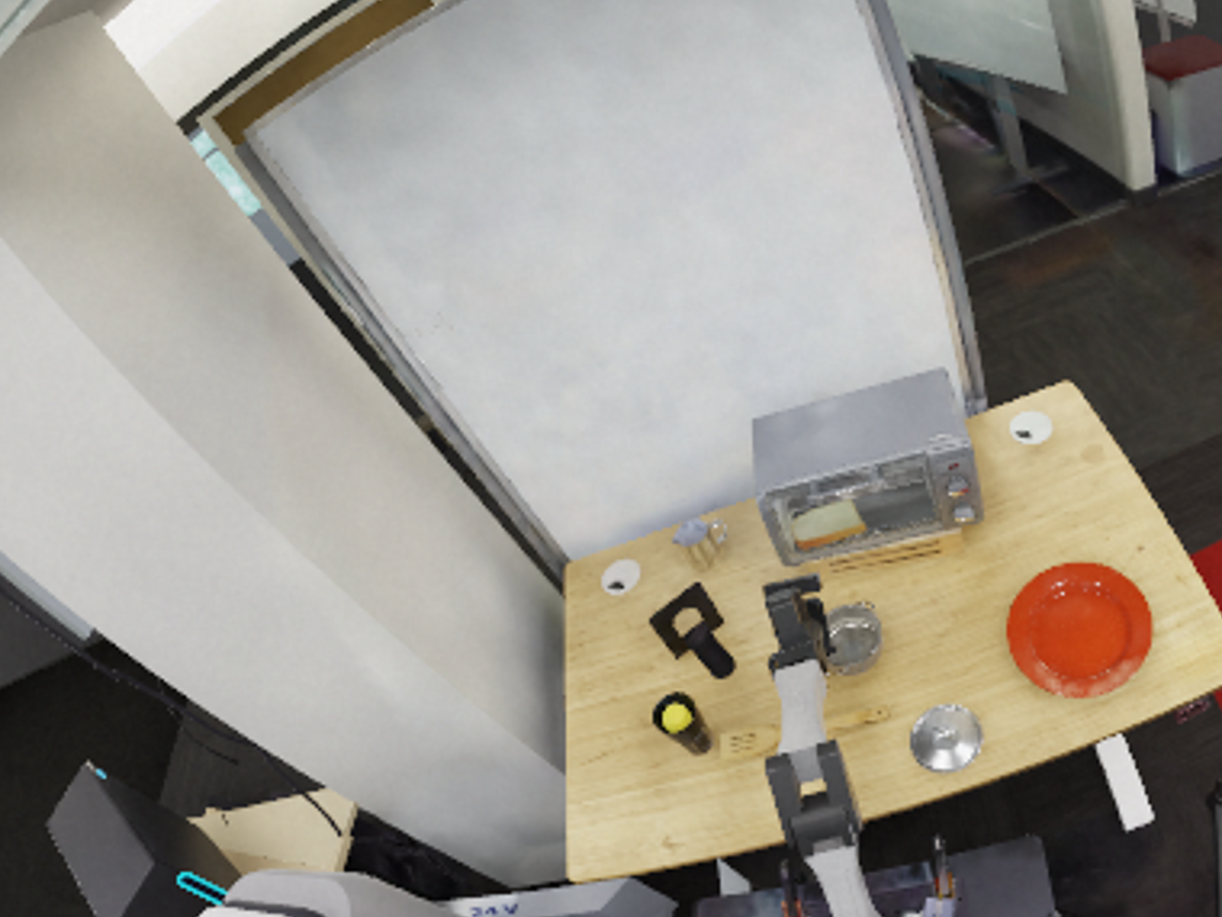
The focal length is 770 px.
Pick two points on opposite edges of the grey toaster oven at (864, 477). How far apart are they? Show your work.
Actual span ≈ 28.2 cm
Opposite edges: (845, 393), (881, 545)
Span in the image = √((881 - 845)² + (545 - 393)²) = 156 px
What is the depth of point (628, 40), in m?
1.057
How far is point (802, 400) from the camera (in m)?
1.528
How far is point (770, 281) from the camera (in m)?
1.350
